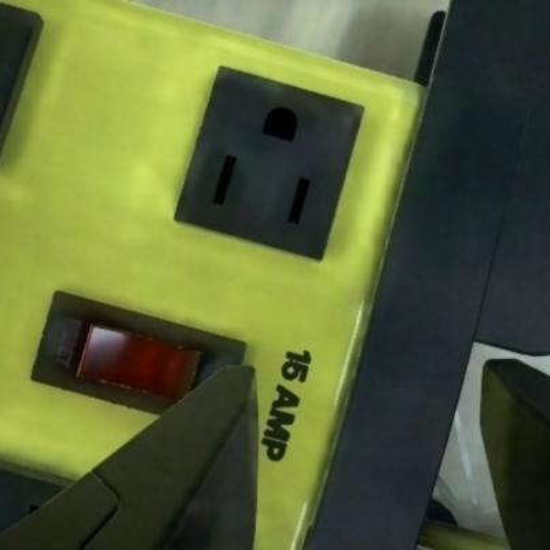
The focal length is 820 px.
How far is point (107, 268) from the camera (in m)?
0.135
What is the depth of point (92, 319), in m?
0.133
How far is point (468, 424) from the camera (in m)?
0.179
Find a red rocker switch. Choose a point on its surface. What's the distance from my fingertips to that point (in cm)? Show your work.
Where the fingertips would meet: pixel (368, 400), depth ~ 10.9 cm
Red rocker switch: pixel (132, 367), depth ~ 13.2 cm
Forward = object depth - fingertip depth = 13.2 - 10.9 = 2.3 cm
Right of the fingertips ~ -3.6 cm
Down from the fingertips ~ -0.2 cm
Distance = sqrt(forward**2 + right**2 + down**2) = sqrt(2.3**2 + (-3.6)**2 + (-0.2)**2) = 4.3 cm
